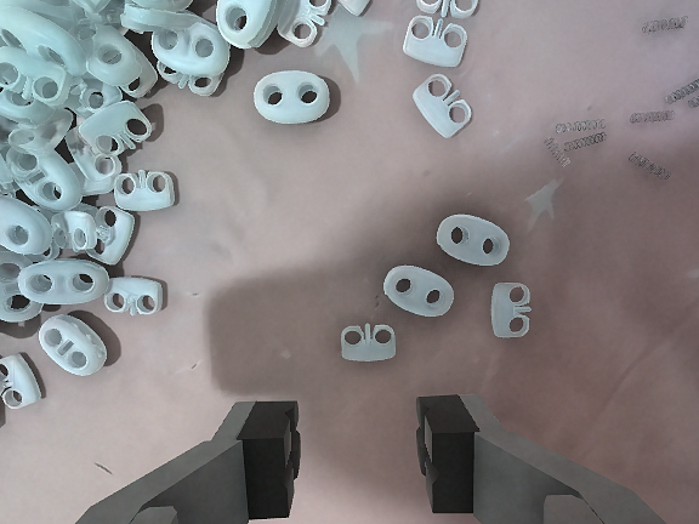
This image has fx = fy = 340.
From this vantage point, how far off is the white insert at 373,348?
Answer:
Approximately 112 mm.
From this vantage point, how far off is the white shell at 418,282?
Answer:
Approximately 104 mm.
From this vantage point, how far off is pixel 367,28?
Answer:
Approximately 104 mm.
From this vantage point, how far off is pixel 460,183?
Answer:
Approximately 108 mm.
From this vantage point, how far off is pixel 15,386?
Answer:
Approximately 116 mm.
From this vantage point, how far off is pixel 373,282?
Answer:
Approximately 113 mm.
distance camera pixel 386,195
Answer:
Approximately 110 mm.
